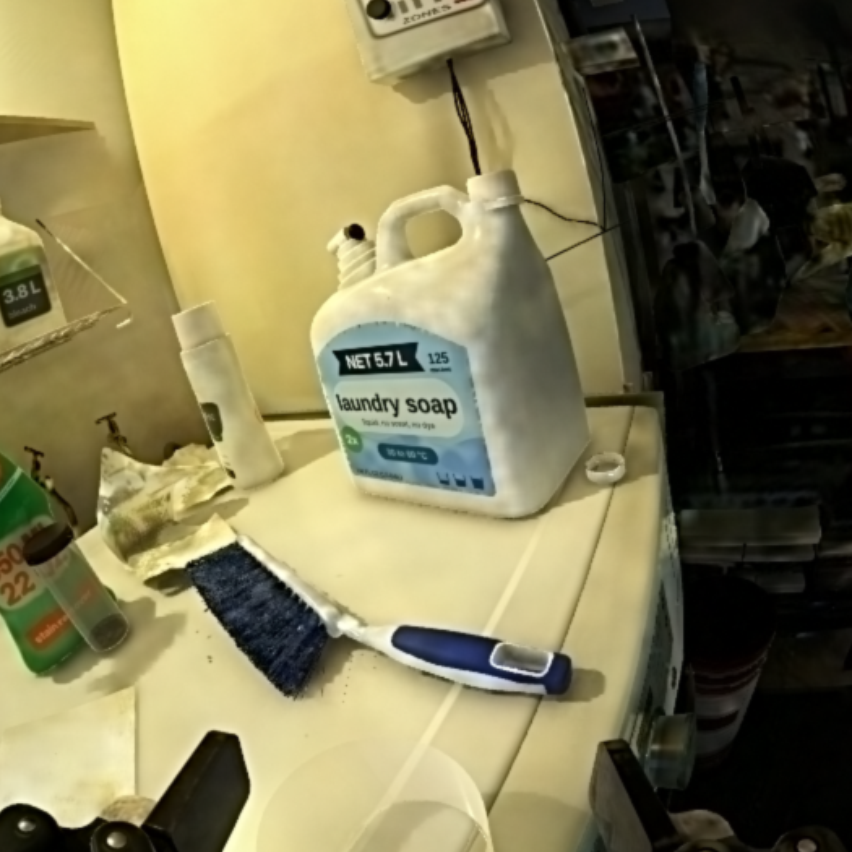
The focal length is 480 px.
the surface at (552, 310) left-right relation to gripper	right
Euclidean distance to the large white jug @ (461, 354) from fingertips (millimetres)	254
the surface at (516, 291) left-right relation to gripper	right
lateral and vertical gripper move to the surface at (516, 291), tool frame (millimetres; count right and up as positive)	[62, 166]
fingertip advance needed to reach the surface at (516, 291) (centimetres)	23.4
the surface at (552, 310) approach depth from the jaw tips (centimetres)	28.3
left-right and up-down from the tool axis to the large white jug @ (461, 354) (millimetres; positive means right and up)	[22, 119]
